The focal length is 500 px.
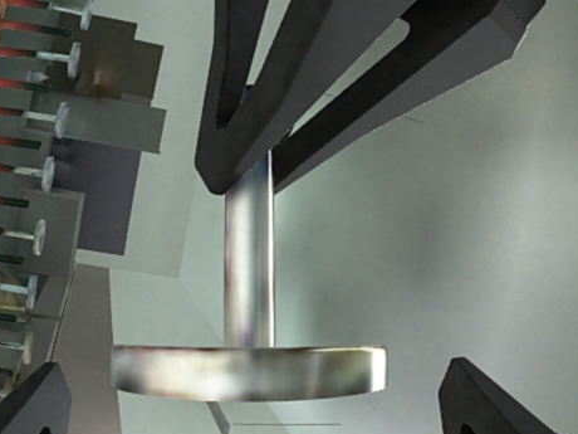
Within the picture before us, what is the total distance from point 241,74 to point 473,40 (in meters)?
0.056

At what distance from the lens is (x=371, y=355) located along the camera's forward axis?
9.6 centimetres

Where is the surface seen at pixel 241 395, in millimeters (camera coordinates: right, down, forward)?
(-8, 31, 82)

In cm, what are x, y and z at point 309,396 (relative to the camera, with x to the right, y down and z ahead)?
(0.4, 3.2, 8.4)

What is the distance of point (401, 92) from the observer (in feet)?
0.350

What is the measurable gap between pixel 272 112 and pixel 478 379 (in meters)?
0.069

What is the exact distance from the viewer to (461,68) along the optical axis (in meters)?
0.104

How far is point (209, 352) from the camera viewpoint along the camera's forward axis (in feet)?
0.276

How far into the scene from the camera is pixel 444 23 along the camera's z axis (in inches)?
3.87

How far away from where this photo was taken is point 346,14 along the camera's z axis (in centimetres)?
8.0

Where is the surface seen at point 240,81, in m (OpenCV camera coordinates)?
(-0.012, -0.033, 0.119)

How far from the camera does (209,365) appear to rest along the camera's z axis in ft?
0.274

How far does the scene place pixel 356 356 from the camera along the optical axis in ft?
0.302

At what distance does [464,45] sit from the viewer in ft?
0.320
